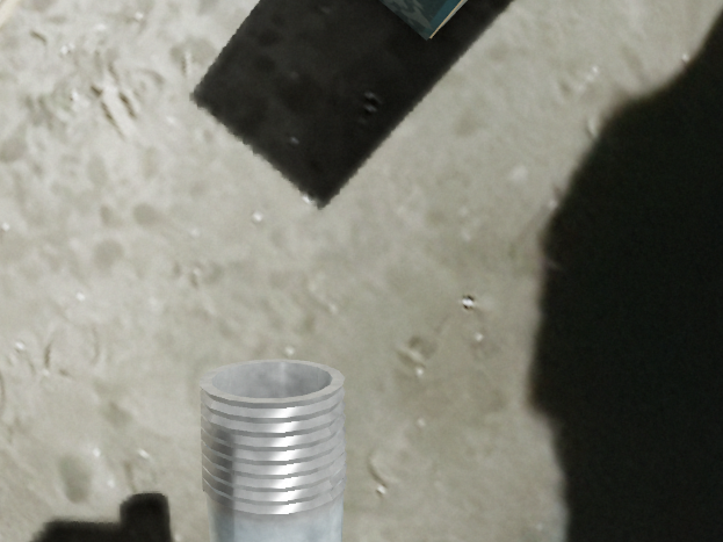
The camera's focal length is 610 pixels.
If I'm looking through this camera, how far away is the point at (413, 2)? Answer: I'd say 195 mm.
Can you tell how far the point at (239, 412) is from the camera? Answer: Estimated at 68 mm.
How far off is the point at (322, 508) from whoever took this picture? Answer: The depth is 72 mm.
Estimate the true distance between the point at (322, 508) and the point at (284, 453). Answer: Roughly 10 mm in a straight line.
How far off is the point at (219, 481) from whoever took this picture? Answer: 71 mm.
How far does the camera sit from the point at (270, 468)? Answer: It's roughly 69 mm from the lens.
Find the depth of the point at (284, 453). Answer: Close to 69 mm.
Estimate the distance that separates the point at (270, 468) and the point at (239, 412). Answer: Around 8 mm, point to point.
